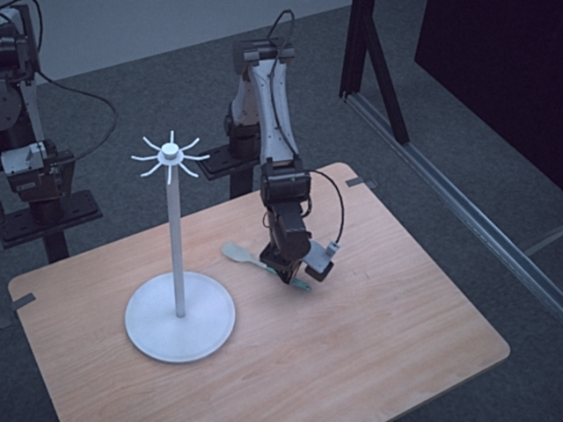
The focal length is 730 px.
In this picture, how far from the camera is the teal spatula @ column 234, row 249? About 1.50m.
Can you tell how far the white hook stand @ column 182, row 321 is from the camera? About 1.36m.
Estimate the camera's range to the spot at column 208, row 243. About 1.52m.
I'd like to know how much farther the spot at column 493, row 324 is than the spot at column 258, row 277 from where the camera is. About 0.70m.
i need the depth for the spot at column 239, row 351 About 1.34m.
